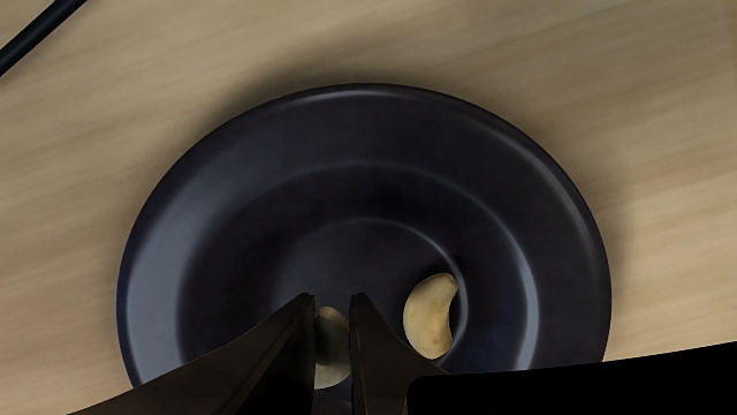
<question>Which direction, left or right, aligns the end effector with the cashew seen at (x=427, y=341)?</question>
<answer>Right</answer>
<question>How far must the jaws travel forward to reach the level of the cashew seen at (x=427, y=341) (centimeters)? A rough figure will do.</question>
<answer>1 cm</answer>
